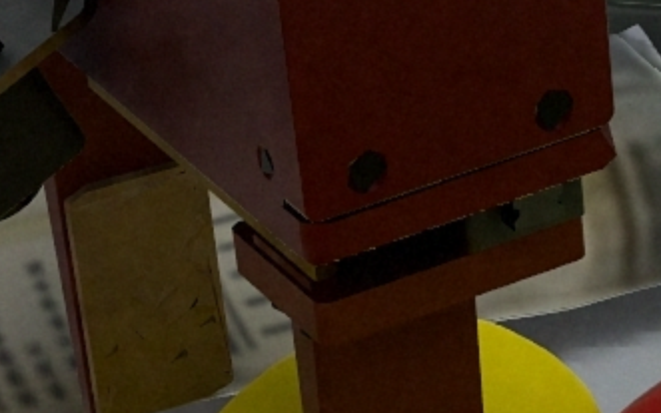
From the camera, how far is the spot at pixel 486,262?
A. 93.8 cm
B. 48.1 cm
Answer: B
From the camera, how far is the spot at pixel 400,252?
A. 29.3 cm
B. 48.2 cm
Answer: B
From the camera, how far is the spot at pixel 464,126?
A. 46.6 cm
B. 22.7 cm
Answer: A
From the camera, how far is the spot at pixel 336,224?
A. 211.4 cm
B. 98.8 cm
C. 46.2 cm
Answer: C
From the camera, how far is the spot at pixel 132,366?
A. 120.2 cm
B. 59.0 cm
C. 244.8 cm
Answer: B
